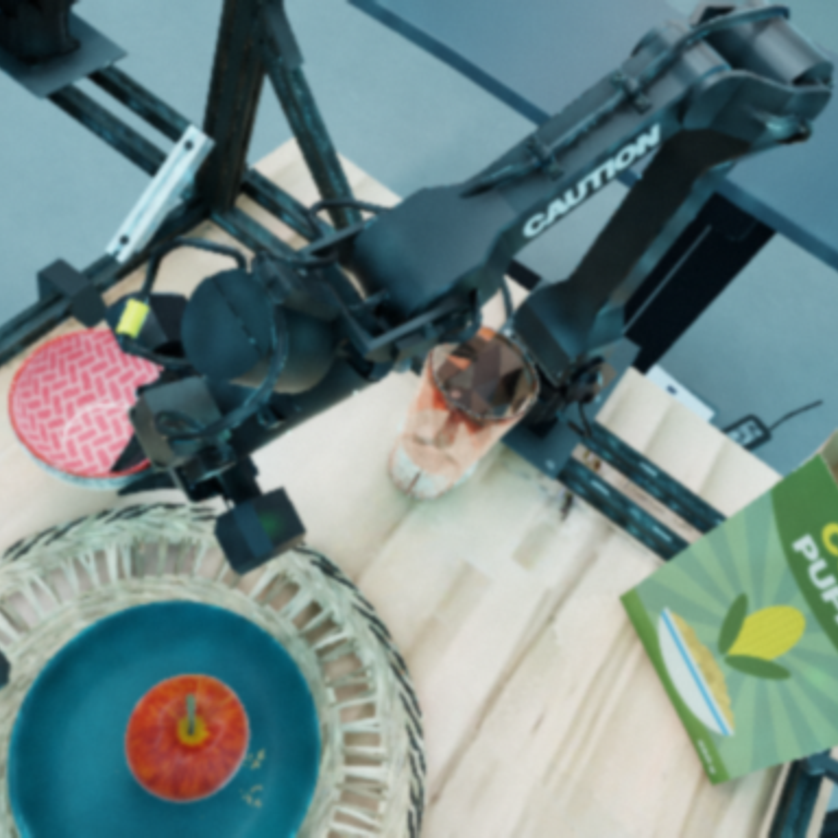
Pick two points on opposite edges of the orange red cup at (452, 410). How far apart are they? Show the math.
Actual span: about 8.1 cm
Endpoints: (419, 377), (490, 449)
Apparent span = sqrt((490 - 419)^2 + (449 - 377)^2) = 101 px
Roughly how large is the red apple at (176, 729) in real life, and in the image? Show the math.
Actual span: about 7.3 cm
Endpoints: (144, 696), (228, 781)
Apparent span = sqrt((228 - 144)^2 + (781 - 696)^2) = 120 px
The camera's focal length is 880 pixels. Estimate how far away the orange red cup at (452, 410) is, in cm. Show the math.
Distance = focal length * actual span / apparent span = 880 * 8.1 / 101 = 70.6 cm
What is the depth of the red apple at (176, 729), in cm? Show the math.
Distance = focal length * actual span / apparent span = 880 * 7.3 / 120 = 53.5 cm
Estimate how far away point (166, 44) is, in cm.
218.6
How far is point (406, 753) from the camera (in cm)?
64.5
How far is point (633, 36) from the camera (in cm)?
142.4
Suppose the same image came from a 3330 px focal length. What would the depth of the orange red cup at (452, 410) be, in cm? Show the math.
Distance = focal length * actual span / apparent span = 3330 * 8.1 / 101 = 267.1 cm
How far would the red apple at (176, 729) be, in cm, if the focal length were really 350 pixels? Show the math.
Distance = focal length * actual span / apparent span = 350 * 7.3 / 120 = 21.3 cm
